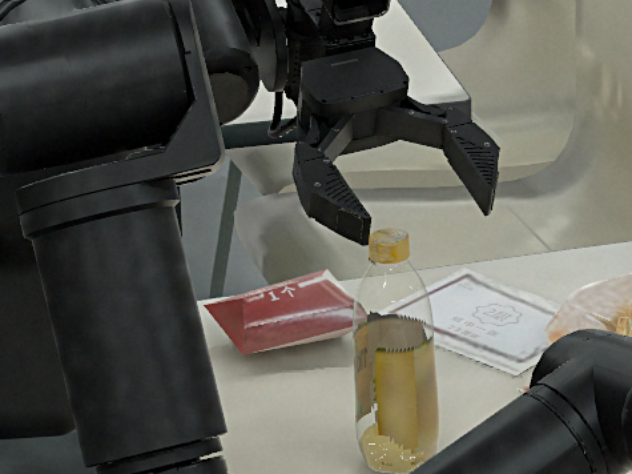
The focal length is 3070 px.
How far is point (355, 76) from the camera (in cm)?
233.4
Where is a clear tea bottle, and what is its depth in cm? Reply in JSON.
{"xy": [387, 364], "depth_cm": 228.1}
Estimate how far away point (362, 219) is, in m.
2.234
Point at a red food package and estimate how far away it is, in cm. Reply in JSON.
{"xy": [308, 306], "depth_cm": 252.8}
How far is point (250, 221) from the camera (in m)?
3.566
